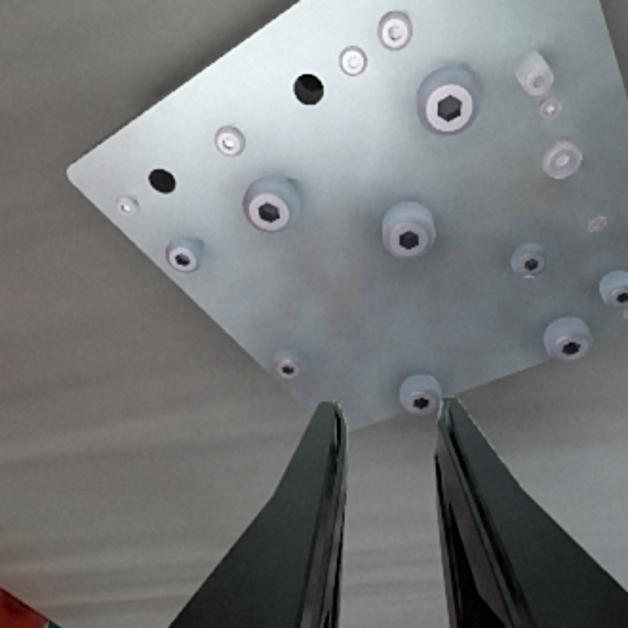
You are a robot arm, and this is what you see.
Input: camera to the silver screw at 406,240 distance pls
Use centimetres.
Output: 12.4
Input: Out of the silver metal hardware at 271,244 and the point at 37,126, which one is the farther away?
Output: point at 37,126
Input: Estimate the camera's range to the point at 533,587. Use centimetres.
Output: 6.4
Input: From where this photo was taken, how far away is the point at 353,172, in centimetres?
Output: 12.0
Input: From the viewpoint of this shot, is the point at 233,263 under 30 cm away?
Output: yes
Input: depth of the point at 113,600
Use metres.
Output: 0.390
